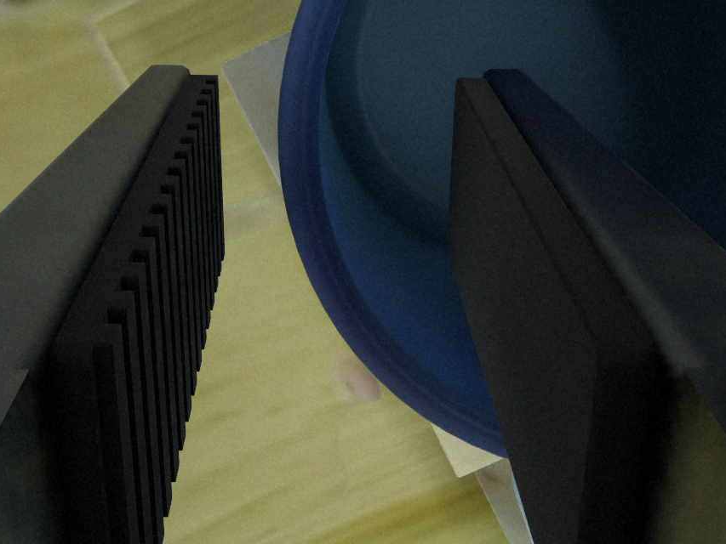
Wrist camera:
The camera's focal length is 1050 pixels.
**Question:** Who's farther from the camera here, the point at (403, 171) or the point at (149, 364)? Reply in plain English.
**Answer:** That's the point at (403, 171).

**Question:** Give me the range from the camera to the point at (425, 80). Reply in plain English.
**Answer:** Approximately 197mm.

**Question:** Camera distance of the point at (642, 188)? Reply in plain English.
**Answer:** Maybe 75mm.

